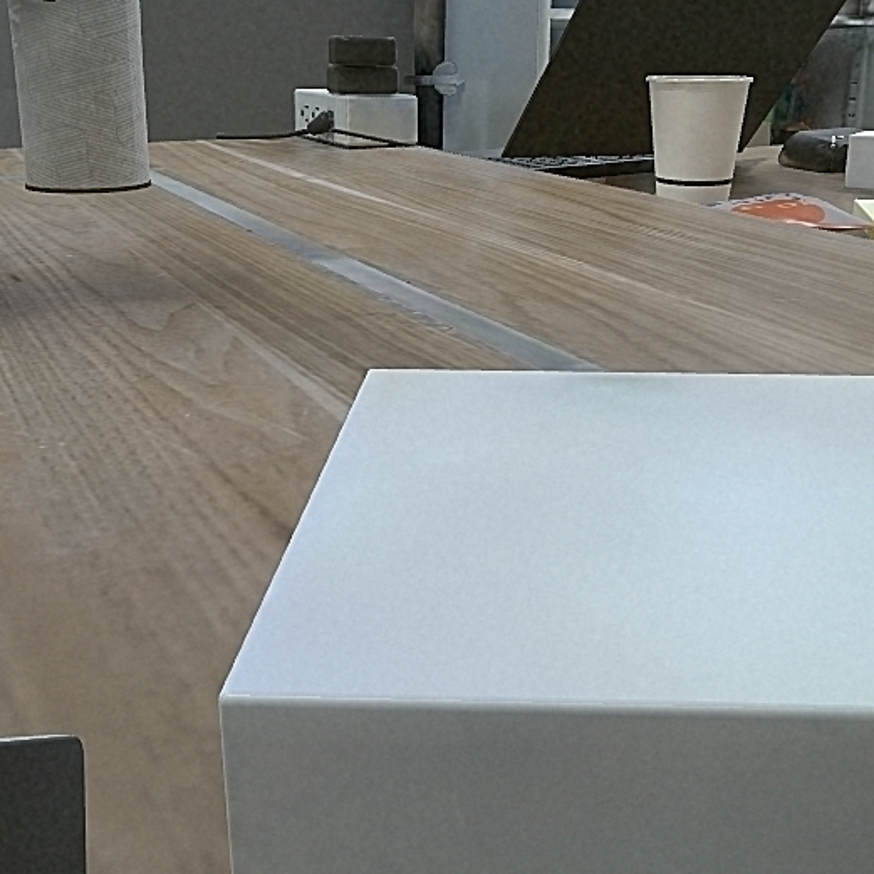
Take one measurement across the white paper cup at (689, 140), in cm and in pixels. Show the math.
True size ≈ 7.2 cm
Opposite edges: (652, 140), (739, 140)
Size in pixels = 739 - 652 = 87 px
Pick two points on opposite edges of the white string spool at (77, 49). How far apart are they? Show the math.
True size ≈ 4.6 cm
Opposite edges: (13, 53), (140, 46)
Size in pixels = √((140 - 13)² + (53 - 46)²) = 127 px
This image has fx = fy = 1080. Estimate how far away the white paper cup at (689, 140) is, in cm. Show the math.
Depth = focal length × true size / size in pixels = 1080 × 7.2 / 87 = 89.4 cm
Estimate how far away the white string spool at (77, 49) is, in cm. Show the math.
Depth = focal length × true size / size in pixels = 1080 × 4.6 / 127 = 39.1 cm
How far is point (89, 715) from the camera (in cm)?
17.0
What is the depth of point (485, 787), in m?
0.066
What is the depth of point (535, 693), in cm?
6.5
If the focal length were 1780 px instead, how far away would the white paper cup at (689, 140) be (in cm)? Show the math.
Depth = focal length × true size / size in pixels = 1780 × 7.2 / 87 = 147.3 cm
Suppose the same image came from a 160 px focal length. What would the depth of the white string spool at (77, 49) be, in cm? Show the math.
Depth = focal length × true size / size in pixels = 160 × 4.6 / 127 = 5.8 cm
